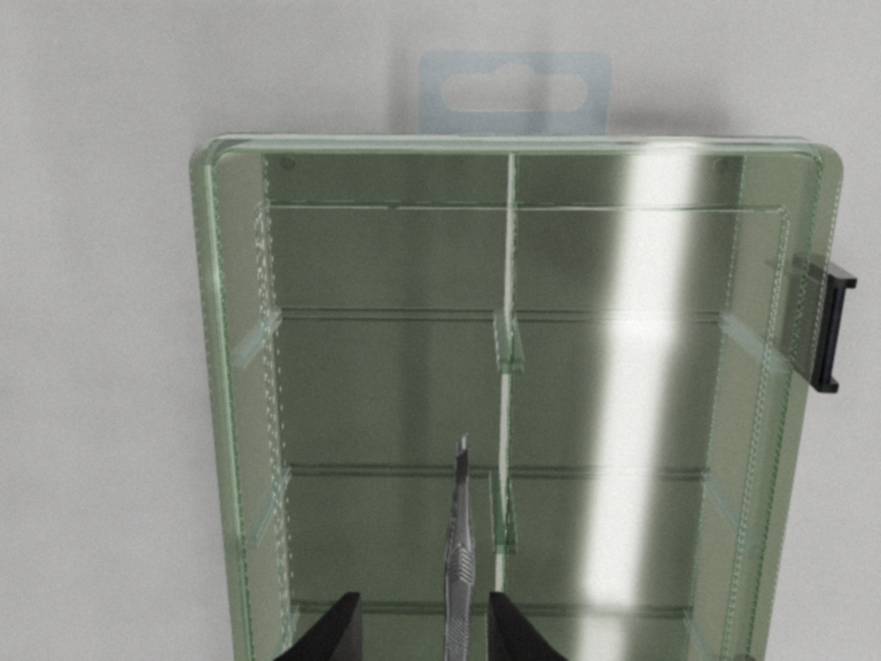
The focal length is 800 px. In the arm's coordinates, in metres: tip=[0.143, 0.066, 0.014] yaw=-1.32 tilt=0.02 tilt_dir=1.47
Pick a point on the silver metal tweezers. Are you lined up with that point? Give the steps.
Silver metal tweezers: pixel (459, 634)
Spot straight below the gripper: (430, 534)
Offset right in the picture ≈ 0.007 m
Offset up in the picture ≈ -0.024 m
Picture right, in the arm's axes = (cos(yaw), sin(yaw)) = (cos(-1.32), sin(-1.32)) = (0.248, -0.969)
Picture up, in the arm's axes = (-sin(yaw), cos(yaw)) = (0.969, 0.248)
Move = offset right × picture right + offset up × picture up = 0.007 × (0.248, -0.969) + (-0.024) × (0.969, 0.248) = (-0.022, -0.013) m
New position = tip + move = (0.143, 0.066) + (-0.022, -0.013) = (0.121, 0.053) m
Distance to move = √((-0.022)² + (-0.013)²) = 0.026 m
Lined up (within 0.02 m)? 0.026 ≥ 0.02, so no
